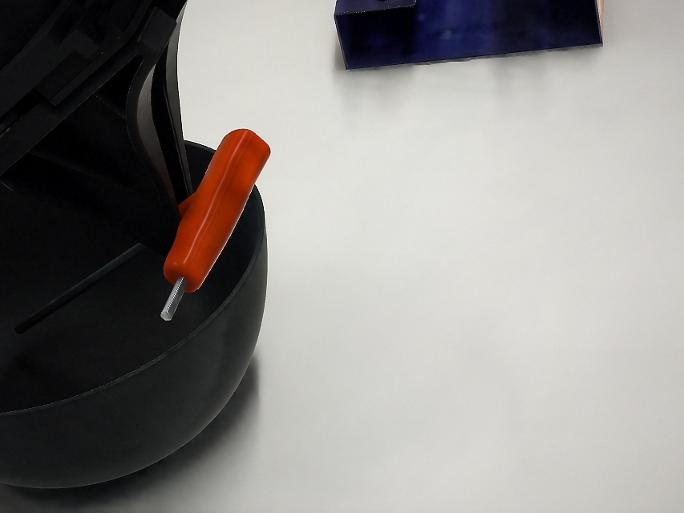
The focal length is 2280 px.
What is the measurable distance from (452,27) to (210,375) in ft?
0.98

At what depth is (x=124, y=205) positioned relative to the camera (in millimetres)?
853

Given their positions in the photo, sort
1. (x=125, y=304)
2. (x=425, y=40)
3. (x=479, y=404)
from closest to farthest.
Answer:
(x=479, y=404)
(x=125, y=304)
(x=425, y=40)

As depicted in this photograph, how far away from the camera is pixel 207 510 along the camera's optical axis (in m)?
0.86

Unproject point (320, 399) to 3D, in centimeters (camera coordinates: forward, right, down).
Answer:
(90.0, -0.9, 5.7)

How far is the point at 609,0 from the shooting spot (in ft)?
3.54

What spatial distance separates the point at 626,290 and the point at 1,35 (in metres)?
0.28

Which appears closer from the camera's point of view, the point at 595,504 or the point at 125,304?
the point at 595,504

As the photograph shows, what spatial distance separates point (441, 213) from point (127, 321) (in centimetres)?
14.2

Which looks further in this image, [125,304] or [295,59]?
[295,59]

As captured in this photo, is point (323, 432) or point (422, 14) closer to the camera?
point (323, 432)

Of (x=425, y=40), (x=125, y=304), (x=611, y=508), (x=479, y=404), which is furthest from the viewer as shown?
(x=425, y=40)

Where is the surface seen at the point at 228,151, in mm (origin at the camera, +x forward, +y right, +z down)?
(848, -42, -39)

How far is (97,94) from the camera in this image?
798 millimetres

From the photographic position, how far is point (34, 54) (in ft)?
2.54

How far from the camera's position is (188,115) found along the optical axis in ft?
3.52

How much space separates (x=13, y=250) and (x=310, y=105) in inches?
6.78

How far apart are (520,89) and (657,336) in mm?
186

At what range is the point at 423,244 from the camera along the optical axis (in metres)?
0.96

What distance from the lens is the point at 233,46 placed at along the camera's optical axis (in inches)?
43.74

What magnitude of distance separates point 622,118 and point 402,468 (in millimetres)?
227

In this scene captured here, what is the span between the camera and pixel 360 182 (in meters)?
1.01

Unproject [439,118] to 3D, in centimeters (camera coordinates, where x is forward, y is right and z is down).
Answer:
(103.2, 4.4, -6.3)
